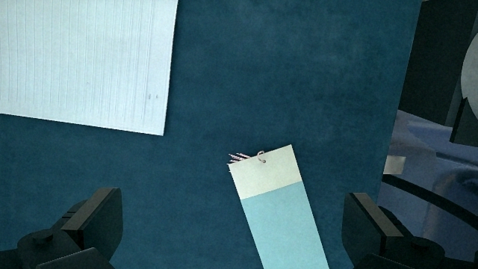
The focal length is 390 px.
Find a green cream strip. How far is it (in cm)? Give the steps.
Pixel: (275, 240)
Edges: (248, 221), (309, 202)
Span in pixels = √((309 − 248)² + (221 − 202)²) = 64 px
True span ≈ 6.9 cm
Depth = focal length × true span / span in pixels = 390 × 6.9 / 64 = 42.0 cm
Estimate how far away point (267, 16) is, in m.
0.375
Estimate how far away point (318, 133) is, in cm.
40.1
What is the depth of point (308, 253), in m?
0.426
